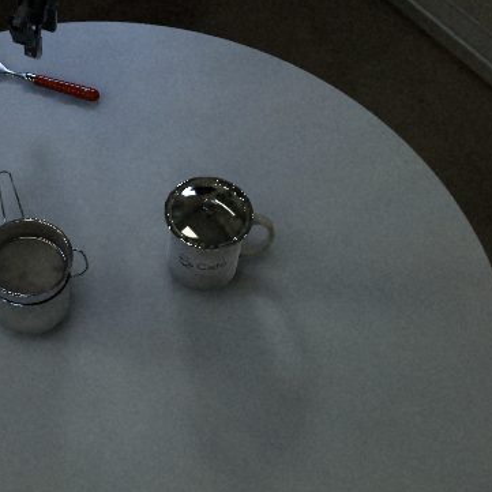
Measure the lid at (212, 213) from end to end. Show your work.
Real span ~ 9.8 cm
Opposite edges: (163, 213), (253, 213)
Apparent span = 253 - 163 = 90 px
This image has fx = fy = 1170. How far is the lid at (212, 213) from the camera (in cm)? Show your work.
Distance from the camera = focal length * real span / apparent span = 1170 * 9.8 / 90 = 127.4 cm
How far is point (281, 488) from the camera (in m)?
1.195
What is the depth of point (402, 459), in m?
1.215
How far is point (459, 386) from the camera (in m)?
1.266
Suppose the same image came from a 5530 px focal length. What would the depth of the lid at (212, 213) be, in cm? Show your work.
Distance from the camera = focal length * real span / apparent span = 5530 * 9.8 / 90 = 602.2 cm
